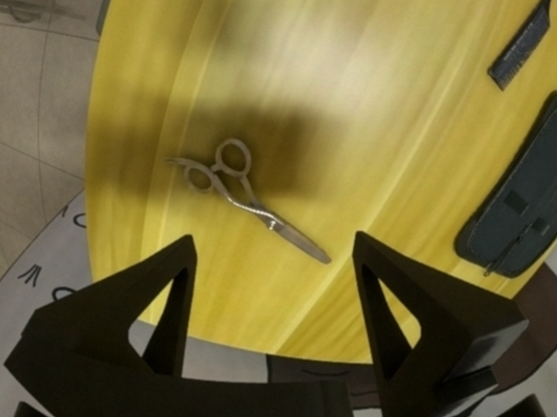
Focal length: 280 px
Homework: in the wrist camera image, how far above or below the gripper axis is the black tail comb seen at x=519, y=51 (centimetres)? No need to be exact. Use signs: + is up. 10
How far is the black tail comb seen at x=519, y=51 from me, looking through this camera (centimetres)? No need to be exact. 16
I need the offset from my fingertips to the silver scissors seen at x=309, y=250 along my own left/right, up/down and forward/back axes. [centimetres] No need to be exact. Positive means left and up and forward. -3, -9, 9
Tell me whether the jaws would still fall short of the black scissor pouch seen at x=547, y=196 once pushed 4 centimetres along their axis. yes
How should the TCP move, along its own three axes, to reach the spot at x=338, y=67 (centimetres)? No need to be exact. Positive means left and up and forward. -4, 7, 10
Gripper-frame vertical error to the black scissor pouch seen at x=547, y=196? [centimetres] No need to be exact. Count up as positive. -4
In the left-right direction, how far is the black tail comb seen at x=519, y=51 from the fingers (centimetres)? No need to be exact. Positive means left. -21
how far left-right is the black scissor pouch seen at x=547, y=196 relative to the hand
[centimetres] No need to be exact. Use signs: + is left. -31
